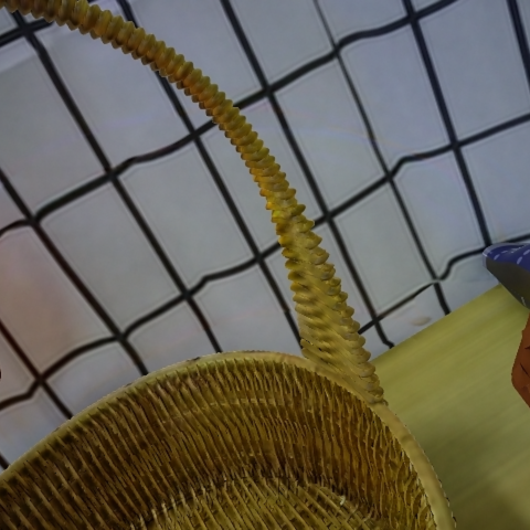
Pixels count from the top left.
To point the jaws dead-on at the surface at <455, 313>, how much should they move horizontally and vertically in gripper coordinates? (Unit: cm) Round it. 15 cm right, then 15 cm down.
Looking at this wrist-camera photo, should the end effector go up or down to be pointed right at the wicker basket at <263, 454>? Down.
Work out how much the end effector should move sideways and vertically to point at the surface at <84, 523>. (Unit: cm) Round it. 10 cm left, then 22 cm down.
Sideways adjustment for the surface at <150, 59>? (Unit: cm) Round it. 3 cm left.
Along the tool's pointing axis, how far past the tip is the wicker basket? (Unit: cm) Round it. 16 cm.
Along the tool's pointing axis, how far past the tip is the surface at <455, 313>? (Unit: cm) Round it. 26 cm.
